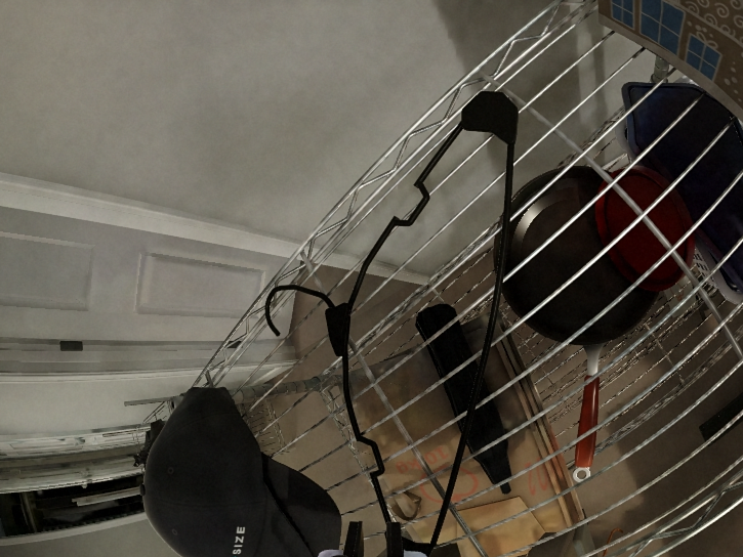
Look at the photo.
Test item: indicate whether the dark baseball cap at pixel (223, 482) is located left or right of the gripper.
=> left
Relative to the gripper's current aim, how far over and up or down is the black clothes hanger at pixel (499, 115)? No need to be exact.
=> right by 9 cm; up by 27 cm
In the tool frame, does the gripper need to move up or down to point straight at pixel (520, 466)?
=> down
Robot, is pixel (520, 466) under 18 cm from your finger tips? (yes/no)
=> no
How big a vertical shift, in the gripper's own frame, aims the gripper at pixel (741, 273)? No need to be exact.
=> up by 17 cm
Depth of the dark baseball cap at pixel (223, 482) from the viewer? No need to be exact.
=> about 26 cm
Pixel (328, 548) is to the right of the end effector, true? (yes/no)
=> no
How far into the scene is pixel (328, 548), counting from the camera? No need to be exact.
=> about 26 cm
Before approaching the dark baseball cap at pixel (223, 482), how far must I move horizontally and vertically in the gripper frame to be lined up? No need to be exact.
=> left by 15 cm; down by 3 cm
